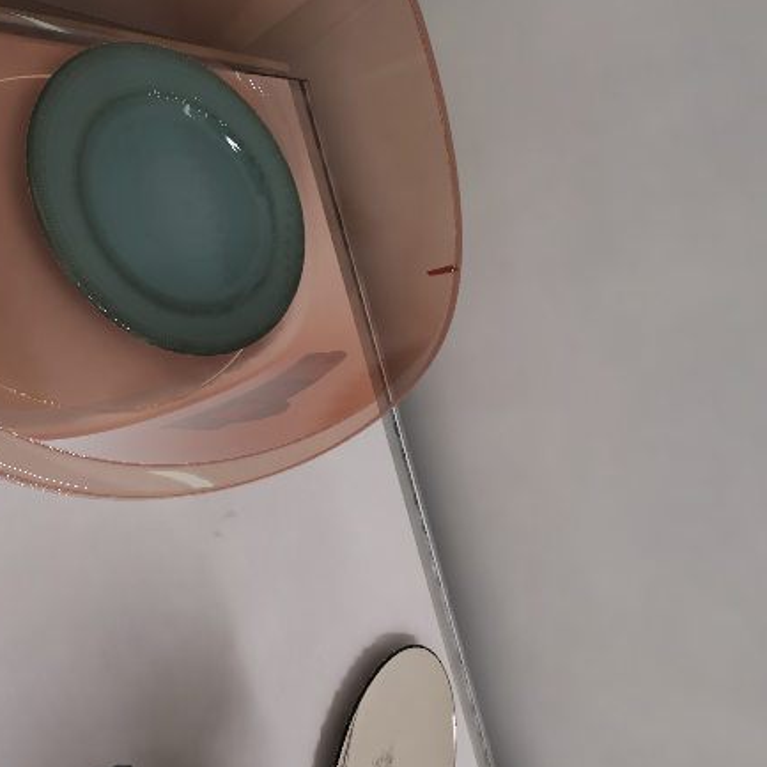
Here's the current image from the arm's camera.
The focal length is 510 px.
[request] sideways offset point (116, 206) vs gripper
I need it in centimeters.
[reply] 14.7 cm left.
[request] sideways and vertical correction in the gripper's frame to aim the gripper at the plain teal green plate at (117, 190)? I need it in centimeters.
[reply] 14.6 cm left, then 12.7 cm up.
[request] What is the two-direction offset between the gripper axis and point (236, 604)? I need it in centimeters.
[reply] 7.6 cm left, then 18.2 cm down.
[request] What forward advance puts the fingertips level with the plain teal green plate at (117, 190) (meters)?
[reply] Approx. 0.281 m.
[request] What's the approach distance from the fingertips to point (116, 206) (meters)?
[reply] Approx. 0.276 m.
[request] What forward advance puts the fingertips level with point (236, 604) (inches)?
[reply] Approx. 10.6 in.
